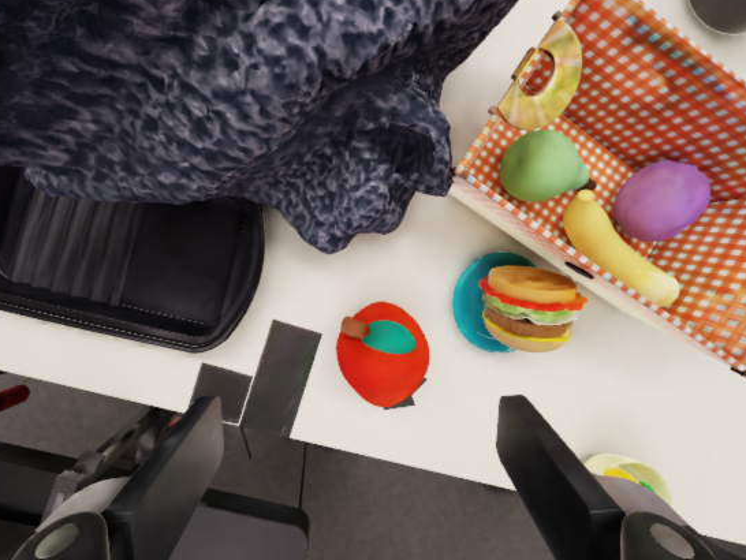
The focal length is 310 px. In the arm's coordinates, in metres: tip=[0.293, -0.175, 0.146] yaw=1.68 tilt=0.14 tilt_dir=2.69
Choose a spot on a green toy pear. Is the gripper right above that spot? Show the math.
Green toy pear: at (547, 150)
Where the gripper would land: (343, 297)
Gap right in the picture ≈ 0.165 m
Gap up in the picture ≈ 0.129 m
Picture right, in the arm's axes = (cos(yaw), sin(yaw)) = (cos(1.68), sin(1.68)) = (-0.109, 0.994)
Picture up, in the arm's axes = (-sin(yaw), cos(yaw)) = (-0.994, -0.109)
Move = gap right × picture right + gap up × picture up = 0.165 × (-0.109, 0.994) + 0.129 × (-0.994, -0.109) = (-0.146, 0.150) m
Goal = tip + move = (0.293, -0.175) + (-0.146, 0.150) = (0.147, -0.025) m
Length of the move = √((-0.146)² + 0.150²) = 0.209 m
Lined up (within 0.02 m)? 0.209 ≥ 0.02, so no
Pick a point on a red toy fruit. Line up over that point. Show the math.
Red toy fruit: at (375, 368)
Where the gripper would land: (343, 297)
Gap right in the picture ≈ 0.021 m
Gap up in the picture ≈ -0.040 m
Picture right, in the arm's axes = (cos(yaw), sin(yaw)) = (cos(1.68), sin(1.68)) = (-0.109, 0.994)
Picture up, in the arm's axes = (-sin(yaw), cos(yaw)) = (-0.994, -0.109)
Move = gap right × picture right + gap up × picture up = 0.021 × (-0.109, 0.994) + (-0.040) × (-0.994, -0.109) = (0.037, 0.025) m
Goal = tip + move = (0.293, -0.175) + (0.037, 0.025) = (0.330, -0.150) m
Length of the move = √(0.037² + 0.025²) = 0.045 m
Lined up before the move (within 0.02 m)? 0.045 ≥ 0.02, so no
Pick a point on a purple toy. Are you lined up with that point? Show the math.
Purple toy: at (655, 213)
Where the gripper would land: (343, 297)
Gap right in the picture ≈ 0.270 m
Gap up in the picture ≈ 0.079 m
Picture right, in the arm's axes = (cos(yaw), sin(yaw)) = (cos(1.68), sin(1.68)) = (-0.109, 0.994)
Picture up, in the arm's axes = (-sin(yaw), cos(yaw)) = (-0.994, -0.109)
Move = gap right × picture right + gap up × picture up = 0.270 × (-0.109, 0.994) + 0.079 × (-0.994, -0.109) = (-0.108, 0.260) m
Goal = tip + move = (0.293, -0.175) + (-0.108, 0.260) = (0.185, 0.085) m
Length of the move = √((-0.108)² + 0.260²) = 0.282 m
Lined up (within 0.02 m)? 0.282 ≥ 0.02, so no
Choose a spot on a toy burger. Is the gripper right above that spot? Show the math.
Toy burger: at (530, 297)
Where the gripper would land: (343, 297)
Gap right in the picture ≈ 0.143 m
Gap up in the picture ≈ 0.011 m
Picture right, in the arm's axes = (cos(yaw), sin(yaw)) = (cos(1.68), sin(1.68)) = (-0.109, 0.994)
Picture up, in the arm's axes = (-sin(yaw), cos(yaw)) = (-0.994, -0.109)
Move = gap right × picture right + gap up × picture up = 0.143 × (-0.109, 0.994) + 0.011 × (-0.994, -0.109) = (-0.027, 0.141) m
Goal = tip + move = (0.293, -0.175) + (-0.027, 0.141) = (0.266, -0.034) m
Length of the move = √((-0.027)² + 0.141²) = 0.144 m
Lined up (within 0.02 m)? 0.144 ≥ 0.02, so no
